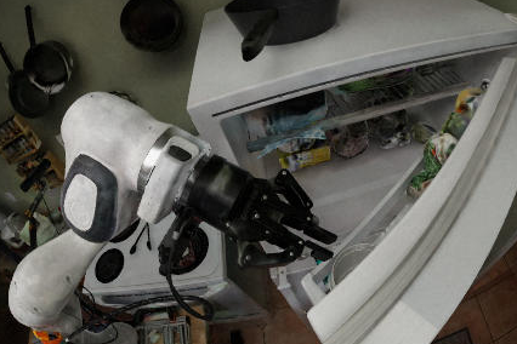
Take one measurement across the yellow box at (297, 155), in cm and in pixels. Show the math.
Actual span ≈ 16.8 cm
Endpoints: (280, 160), (329, 148)
Span in the image = √((329 − 280)² + (160 − 148)²) = 50 px
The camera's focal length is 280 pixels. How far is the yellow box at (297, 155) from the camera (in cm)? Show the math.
Depth = focal length × actual span / span in the image = 280 × 16.8 / 50 = 94.1 cm
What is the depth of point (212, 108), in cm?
43.5
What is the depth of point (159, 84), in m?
1.178
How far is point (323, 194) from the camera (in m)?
0.847
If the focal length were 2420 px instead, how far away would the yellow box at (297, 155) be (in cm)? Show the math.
Depth = focal length × actual span / span in the image = 2420 × 16.8 / 50 = 813.1 cm
